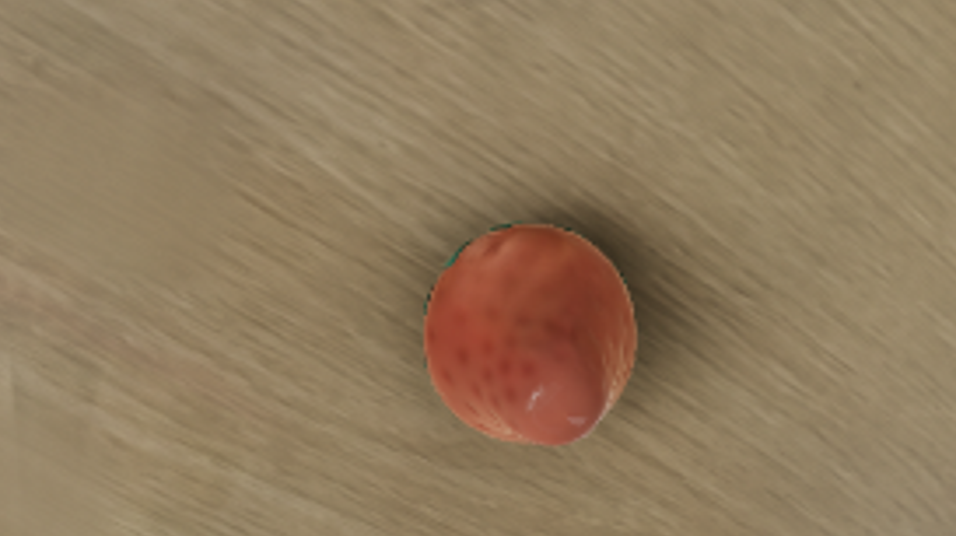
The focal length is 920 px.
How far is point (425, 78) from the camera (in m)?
0.180
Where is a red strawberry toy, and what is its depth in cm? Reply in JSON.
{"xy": [527, 310], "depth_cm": 16.5}
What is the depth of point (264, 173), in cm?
18.7
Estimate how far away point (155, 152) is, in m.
0.185
